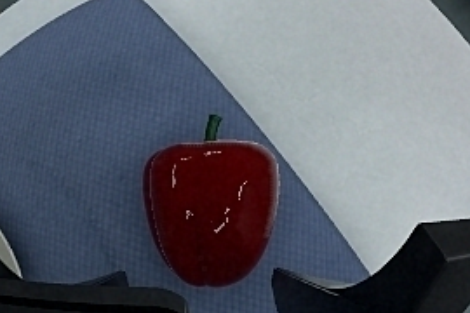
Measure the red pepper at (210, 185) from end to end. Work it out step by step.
True size ≈ 10.1 cm
Edge pixels: (210, 115), (210, 286)
Size in pixels = 286 - 115 = 171 px
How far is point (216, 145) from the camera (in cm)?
17.0
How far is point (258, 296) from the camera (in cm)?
22.3
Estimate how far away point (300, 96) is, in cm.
30.2
